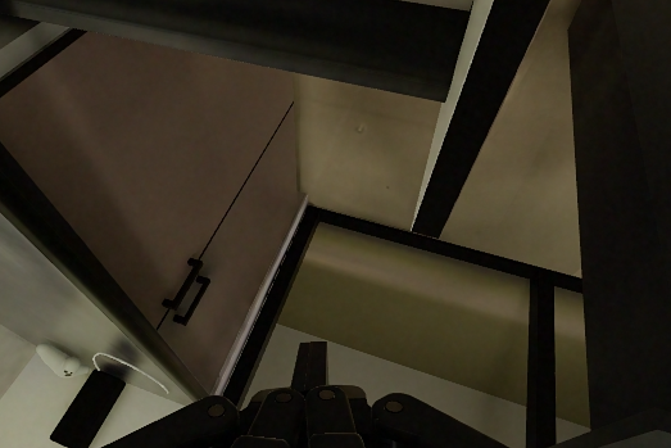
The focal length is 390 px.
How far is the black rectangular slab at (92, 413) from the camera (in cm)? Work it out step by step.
Physical size: about 9.5 cm
Opposite edges: (72, 401), (104, 421)
Size in pixels = sqrt((104 - 72)^2 + (421 - 401)^2) = 38 px
Depth = focal length * physical size / size in pixels = 390 * 9.5 / 38 = 97.5 cm
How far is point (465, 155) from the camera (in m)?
0.196
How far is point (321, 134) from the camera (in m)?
1.251
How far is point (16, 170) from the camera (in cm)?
33.5
